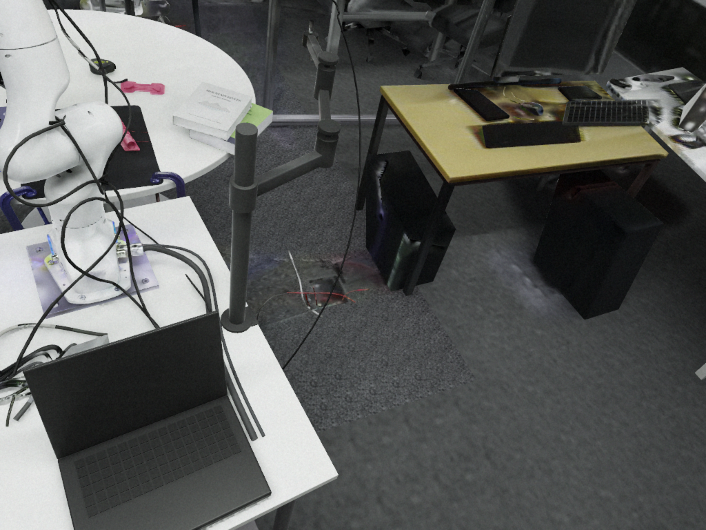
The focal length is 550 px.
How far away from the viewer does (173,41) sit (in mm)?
2239

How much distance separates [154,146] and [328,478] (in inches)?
46.69

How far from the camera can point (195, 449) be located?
3.534ft

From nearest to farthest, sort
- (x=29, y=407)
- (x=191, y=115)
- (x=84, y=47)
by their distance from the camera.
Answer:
(x=29, y=407), (x=191, y=115), (x=84, y=47)

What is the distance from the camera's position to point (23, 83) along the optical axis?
0.985 m

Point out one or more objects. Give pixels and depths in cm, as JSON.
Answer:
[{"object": "laptop", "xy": [136, 439], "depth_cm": 106.9}, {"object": "white book", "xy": [220, 119], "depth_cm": 178.7}]

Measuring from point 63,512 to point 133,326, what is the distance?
1.348 feet

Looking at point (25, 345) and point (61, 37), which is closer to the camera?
point (25, 345)

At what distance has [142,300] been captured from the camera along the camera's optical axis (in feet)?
4.154

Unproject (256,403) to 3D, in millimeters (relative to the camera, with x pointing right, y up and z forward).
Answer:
(-207, -297, 1189)

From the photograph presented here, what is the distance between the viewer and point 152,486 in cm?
101.6

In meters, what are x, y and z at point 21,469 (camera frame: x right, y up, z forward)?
(-0.609, -0.375, 1.015)

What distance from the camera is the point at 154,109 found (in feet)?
6.215

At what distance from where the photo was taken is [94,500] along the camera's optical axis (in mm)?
983

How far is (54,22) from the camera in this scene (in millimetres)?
2169

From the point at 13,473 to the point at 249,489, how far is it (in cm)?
42.8

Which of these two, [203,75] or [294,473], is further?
[203,75]

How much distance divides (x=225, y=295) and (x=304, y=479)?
1.623 ft
